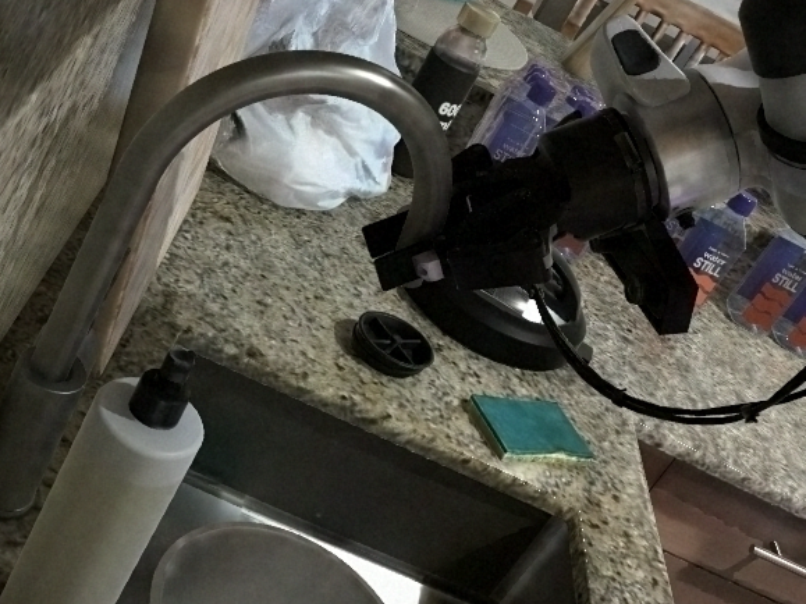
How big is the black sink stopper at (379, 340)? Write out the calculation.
Real span ≈ 8.2 cm
Edges: (353, 327), (429, 365)
Span in pixels = √((429 − 353)² + (365 − 327)²) = 85 px
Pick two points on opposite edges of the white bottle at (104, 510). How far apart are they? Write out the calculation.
Real span ≈ 6.0 cm
Edges: (53, 486), (152, 533)
Span in pixels = √((152 − 53)² + (533 − 486)²) = 110 px
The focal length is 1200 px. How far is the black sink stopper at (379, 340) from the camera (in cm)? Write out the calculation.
Depth = focal length × real span / span in pixels = 1200 × 8.2 / 85 = 115.8 cm
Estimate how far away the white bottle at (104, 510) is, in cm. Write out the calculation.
Depth = focal length × real span / span in pixels = 1200 × 6.0 / 110 = 65.5 cm
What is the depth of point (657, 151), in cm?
72.3
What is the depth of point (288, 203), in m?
1.31
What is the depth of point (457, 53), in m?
1.45
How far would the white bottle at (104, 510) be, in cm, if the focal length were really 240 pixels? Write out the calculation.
Depth = focal length × real span / span in pixels = 240 × 6.0 / 110 = 13.1 cm
